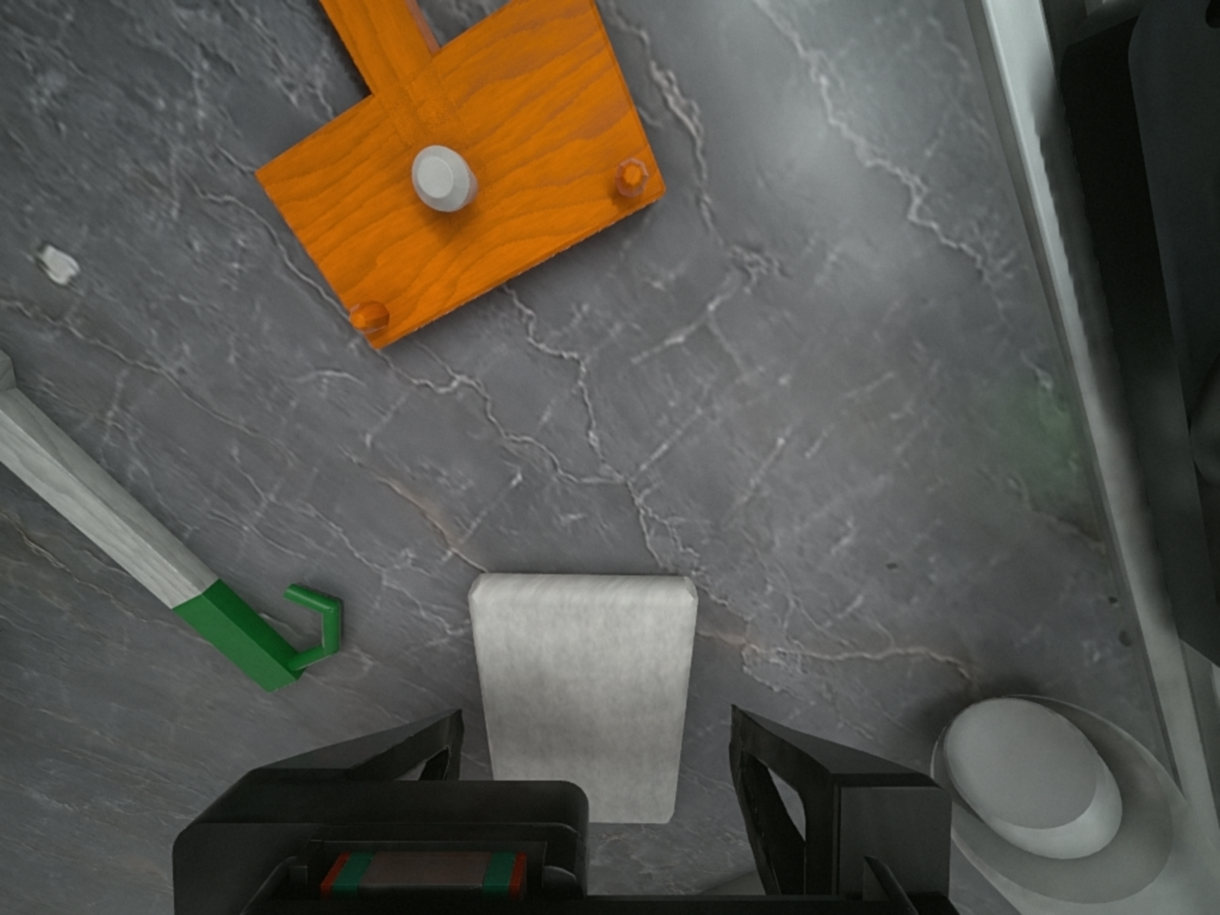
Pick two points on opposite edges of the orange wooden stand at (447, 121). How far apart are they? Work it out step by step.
Real size ≈ 7.5 cm
Endpoints: (280, 212), (607, 36)
Size in the image = sqrt((607 - 280)^2 + (212 - 36)^2) = 371 px
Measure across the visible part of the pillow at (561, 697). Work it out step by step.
Real size ≈ 7.0 cm
Endpoints: (482, 696), (686, 700)
Size in the image = sqrt((686 - 482)^2 + (700 - 696)^2) = 204 px
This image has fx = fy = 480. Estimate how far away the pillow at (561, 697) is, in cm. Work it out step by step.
Distance from the camera = focal length * real size / size in the image = 480 * 7.0 / 204 = 16.5 cm
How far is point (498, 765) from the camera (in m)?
0.18
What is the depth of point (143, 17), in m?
0.10
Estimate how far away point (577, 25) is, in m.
0.09
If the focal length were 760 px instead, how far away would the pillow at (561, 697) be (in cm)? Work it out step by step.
Distance from the camera = focal length * real size / size in the image = 760 * 7.0 / 204 = 26.1 cm
